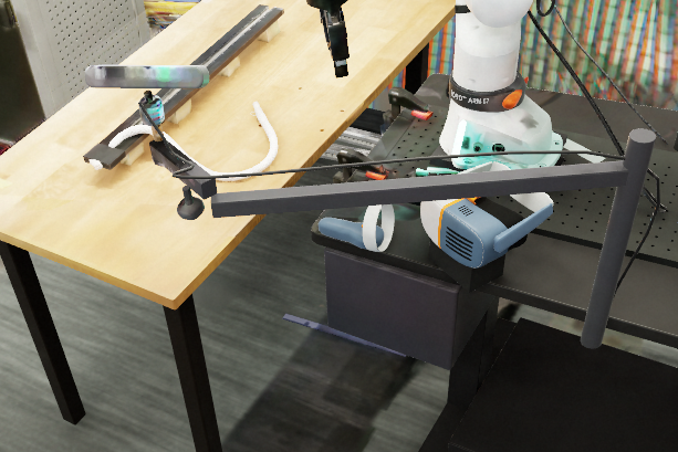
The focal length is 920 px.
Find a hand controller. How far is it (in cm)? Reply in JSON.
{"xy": [347, 229], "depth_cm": 163.4}
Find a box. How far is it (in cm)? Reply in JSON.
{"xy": [374, 309], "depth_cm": 172.7}
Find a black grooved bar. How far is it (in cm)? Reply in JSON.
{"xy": [219, 60], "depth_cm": 202.7}
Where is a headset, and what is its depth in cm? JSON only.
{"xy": [481, 242], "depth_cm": 143.9}
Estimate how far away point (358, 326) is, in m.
1.784
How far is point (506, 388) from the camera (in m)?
2.113
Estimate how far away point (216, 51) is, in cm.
205.3
